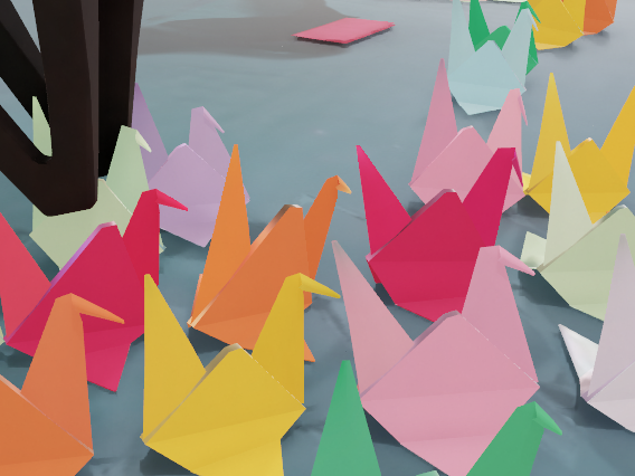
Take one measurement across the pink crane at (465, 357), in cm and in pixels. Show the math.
Actual size ≈ 3.7 cm
Endpoints: (355, 363), (530, 354)
Size in pixels = sqrt((530 - 355)^2 + (363 - 354)^2) = 175 px
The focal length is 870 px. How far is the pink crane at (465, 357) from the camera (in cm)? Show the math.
Depth = focal length * actual size / size in pixels = 870 * 3.7 / 175 = 18.4 cm
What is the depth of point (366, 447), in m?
0.119
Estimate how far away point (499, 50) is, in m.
0.388
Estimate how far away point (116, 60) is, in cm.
22.9
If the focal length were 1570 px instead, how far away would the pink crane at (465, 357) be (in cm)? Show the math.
Depth = focal length * actual size / size in pixels = 1570 * 3.7 / 175 = 33.2 cm
